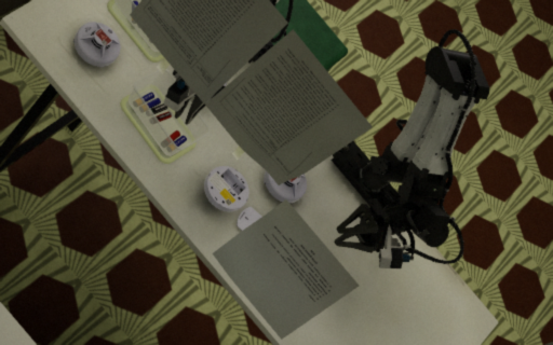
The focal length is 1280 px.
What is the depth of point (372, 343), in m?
2.687
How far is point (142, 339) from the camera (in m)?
3.269
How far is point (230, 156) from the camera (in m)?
2.700
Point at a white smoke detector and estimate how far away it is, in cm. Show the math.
Location: (232, 194)
Edge pixels: (209, 172), (242, 205)
Size in the image = sqrt((242 - 209)^2 + (205 - 172)^2) = 47 px
Real size: about 9.6 cm
Depth = focal length * real size / size in the image = 1280 * 9.6 / 47 = 261.4 cm
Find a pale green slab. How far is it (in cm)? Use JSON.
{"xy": [133, 119], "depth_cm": 261.0}
